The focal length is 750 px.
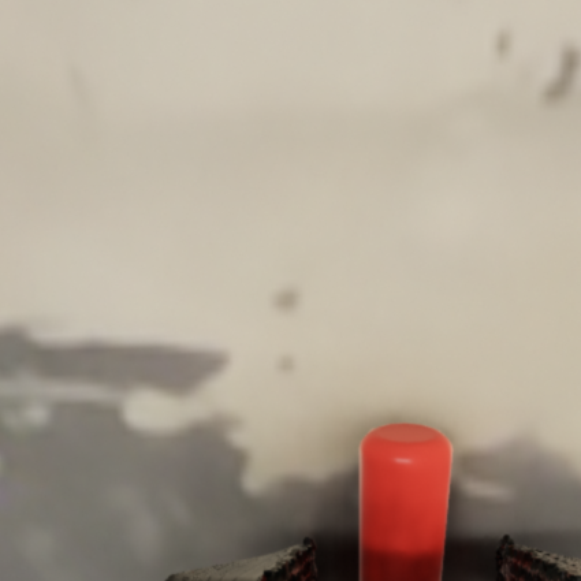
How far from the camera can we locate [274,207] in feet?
0.663

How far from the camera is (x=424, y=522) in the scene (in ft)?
0.602

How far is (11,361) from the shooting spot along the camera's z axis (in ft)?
0.705

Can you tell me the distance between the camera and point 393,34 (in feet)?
0.637

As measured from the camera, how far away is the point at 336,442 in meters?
0.207

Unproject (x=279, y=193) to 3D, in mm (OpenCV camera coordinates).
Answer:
(-2, -23, 202)

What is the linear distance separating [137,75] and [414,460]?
11.5cm

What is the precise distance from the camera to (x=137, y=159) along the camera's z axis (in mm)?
205

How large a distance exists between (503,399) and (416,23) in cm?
9.6

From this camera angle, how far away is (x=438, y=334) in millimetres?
201

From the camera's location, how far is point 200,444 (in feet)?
0.695

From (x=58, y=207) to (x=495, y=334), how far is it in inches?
4.63

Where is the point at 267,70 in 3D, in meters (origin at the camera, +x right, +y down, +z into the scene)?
(-0.004, -0.051, 0.199)
